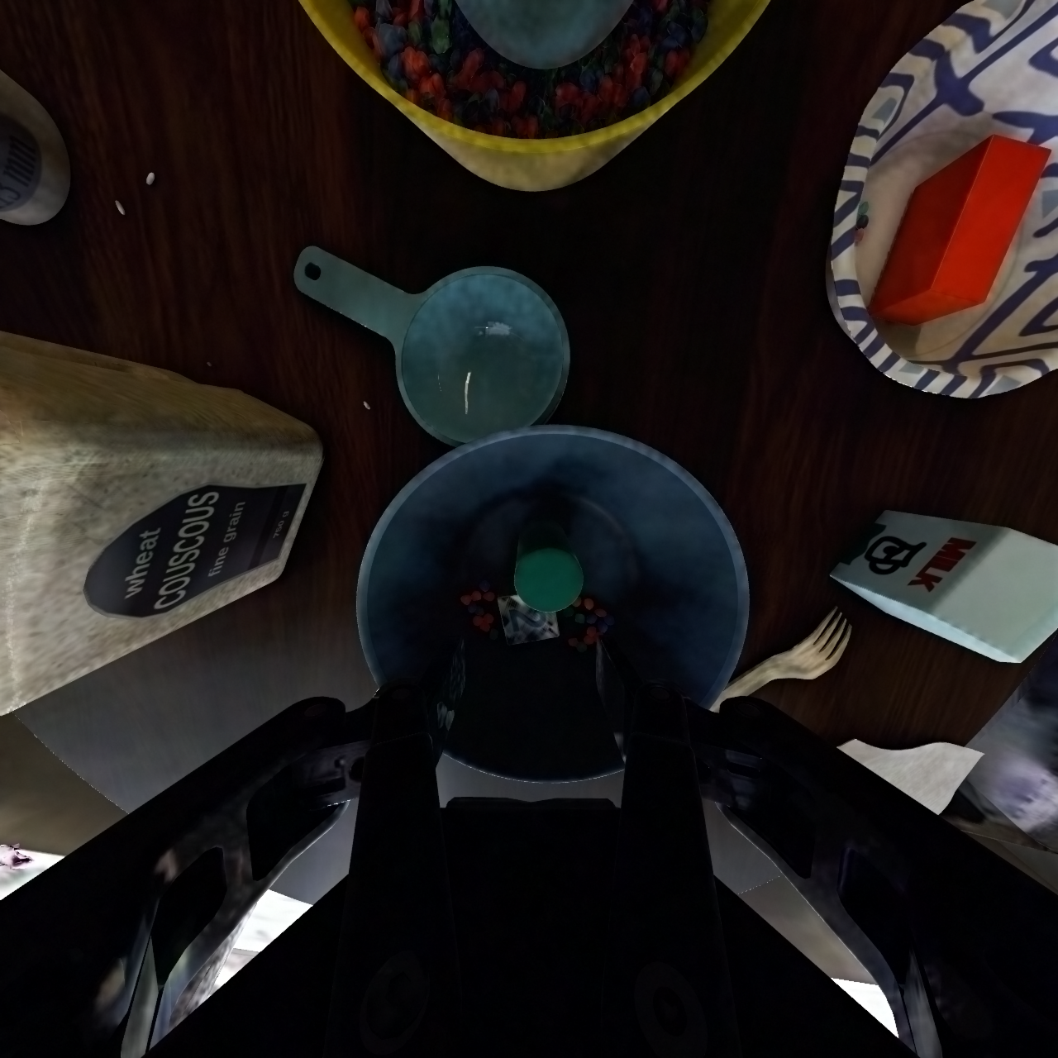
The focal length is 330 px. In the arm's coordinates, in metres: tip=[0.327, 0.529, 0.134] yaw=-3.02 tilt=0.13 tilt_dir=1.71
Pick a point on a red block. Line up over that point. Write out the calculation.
Red block: at (918, 276)
Where the gripper would land: (529, 602)
Gap right in the image ~ 0.182 m
Gap up in the image ~ 0.160 m
Image right, in the arm's axes = (cos(yaw), sin(yaw)) = (cos(-3.02), sin(-3.02)) = (-0.993, -0.121)
Image up, in the arm's axes = (-sin(yaw), cos(yaw)) = (0.121, -0.993)
Move = gap right * image right + gap up * image up = 0.182 * (-0.993, -0.121) + 0.160 * (0.121, -0.993) = (-0.161, -0.181) m
New position = tip + move = (0.327, 0.529) + (-0.161, -0.181) = (0.166, 0.348) m
Length of the move = sqrt((-0.161)**2 + (-0.181)**2) = 0.242 m
Lined up before moving (within 0.02 m)? 0.242 >= 0.02, so no
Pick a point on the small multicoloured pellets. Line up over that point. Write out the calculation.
Small multicoloured pellets: at (483, 96)
Where the gripper would land: (529, 602)
Gap right in the image ~ -0.019 m
Gap up in the image ~ 0.217 m
Image right, in the arm's axes = (cos(yaw), sin(yaw)) = (cos(-3.02), sin(-3.02)) = (-0.993, -0.121)
Image up, in the arm's axes = (-sin(yaw), cos(yaw)) = (0.121, -0.993)
Move = gap right * image right + gap up * image up = -0.019 * (-0.993, -0.121) + 0.217 * (0.121, -0.993) = (0.045, -0.213) m
New position = tip + move = (0.327, 0.529) + (0.045, -0.213) = (0.372, 0.316) m
Length of the move = sqrt(0.045**2 + (-0.213)**2) = 0.218 m
Lined up before moving (within 0.02 m)? 0.218 >= 0.02, so no
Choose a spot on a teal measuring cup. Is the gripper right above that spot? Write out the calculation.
Teal measuring cup: at (514, 348)
Where the gripper would land: (529, 602)
Gap right in the image ~ -0.009 m
Gap up in the image ~ 0.133 m
Image right, in the arm's axes = (cos(yaw), sin(yaw)) = (cos(-3.02), sin(-3.02)) = (-0.993, -0.121)
Image up, in the arm's axes = (-sin(yaw), cos(yaw)) = (0.121, -0.993)
Move = gap right * image right + gap up * image up = -0.009 * (-0.993, -0.121) + 0.133 * (0.121, -0.993) = (0.025, -0.131) m
New position = tip + move = (0.327, 0.529) + (0.025, -0.131) = (0.352, 0.398) m
Length of the move = sqrt(0.025**2 + (-0.131)**2) = 0.133 m
Lined up (within 0.02 m)? 0.133 >= 0.02, so no
